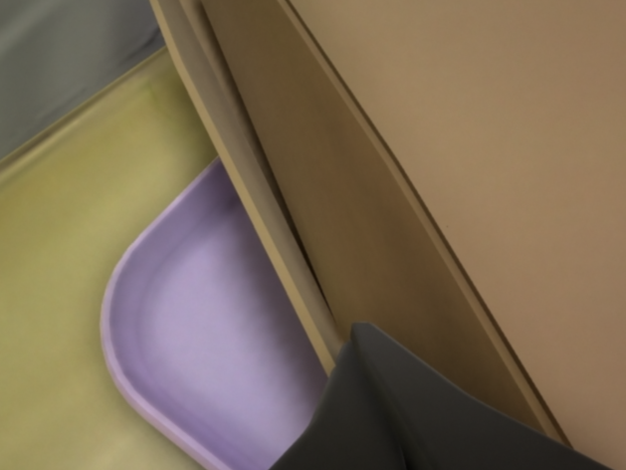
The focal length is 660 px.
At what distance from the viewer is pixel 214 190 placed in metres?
0.187

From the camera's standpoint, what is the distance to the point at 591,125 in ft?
0.313

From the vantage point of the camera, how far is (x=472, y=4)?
0.112 meters

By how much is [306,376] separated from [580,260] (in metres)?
0.094

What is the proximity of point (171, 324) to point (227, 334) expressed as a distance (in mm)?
15

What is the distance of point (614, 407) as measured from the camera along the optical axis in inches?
2.82

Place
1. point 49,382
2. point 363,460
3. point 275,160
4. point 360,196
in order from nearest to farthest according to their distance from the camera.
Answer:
1. point 363,460
2. point 360,196
3. point 275,160
4. point 49,382

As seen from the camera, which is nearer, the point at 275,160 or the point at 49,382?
the point at 275,160

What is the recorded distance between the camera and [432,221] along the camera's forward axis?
0.087 m

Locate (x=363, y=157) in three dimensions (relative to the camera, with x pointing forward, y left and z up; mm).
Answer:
(98, -7, 11)

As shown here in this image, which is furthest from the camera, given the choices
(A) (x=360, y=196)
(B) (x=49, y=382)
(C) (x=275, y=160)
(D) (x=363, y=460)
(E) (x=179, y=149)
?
(E) (x=179, y=149)

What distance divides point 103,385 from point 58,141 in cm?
8.4

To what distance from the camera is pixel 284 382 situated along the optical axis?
0.163 metres

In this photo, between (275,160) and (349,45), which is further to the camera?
(275,160)

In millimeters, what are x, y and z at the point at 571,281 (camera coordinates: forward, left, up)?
(81, -31, -6)

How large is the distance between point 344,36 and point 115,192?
11.2 cm

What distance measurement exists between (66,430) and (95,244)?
0.172 feet

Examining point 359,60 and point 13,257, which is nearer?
point 359,60

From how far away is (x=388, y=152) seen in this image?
0.310ft

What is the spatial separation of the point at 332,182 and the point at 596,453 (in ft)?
0.184

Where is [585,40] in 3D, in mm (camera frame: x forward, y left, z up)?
(106, -43, 31)

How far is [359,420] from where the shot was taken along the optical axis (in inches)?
2.34

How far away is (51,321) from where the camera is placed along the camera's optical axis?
0.175 metres
